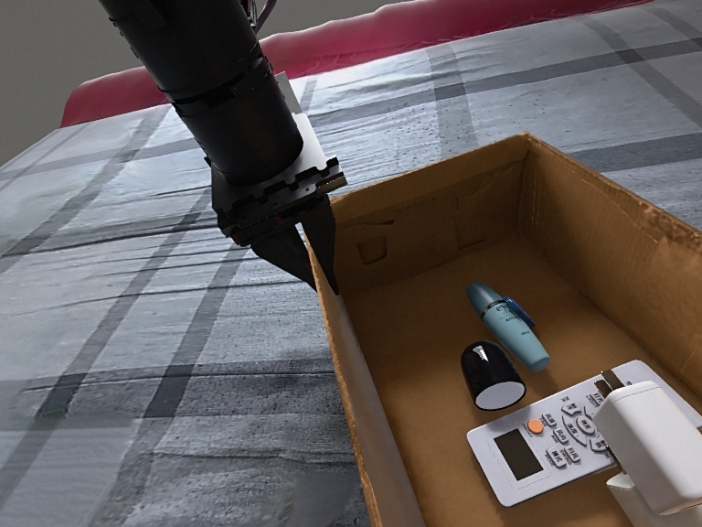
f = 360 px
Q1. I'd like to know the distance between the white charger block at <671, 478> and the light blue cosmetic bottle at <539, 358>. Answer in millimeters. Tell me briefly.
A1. Straight line: 106 millimetres.

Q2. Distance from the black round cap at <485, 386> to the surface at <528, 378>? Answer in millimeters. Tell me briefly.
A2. Estimated: 56 millimetres.

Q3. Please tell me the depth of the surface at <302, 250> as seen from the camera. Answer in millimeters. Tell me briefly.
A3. Depth: 257 millimetres.

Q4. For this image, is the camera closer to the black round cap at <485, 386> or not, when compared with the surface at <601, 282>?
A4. yes

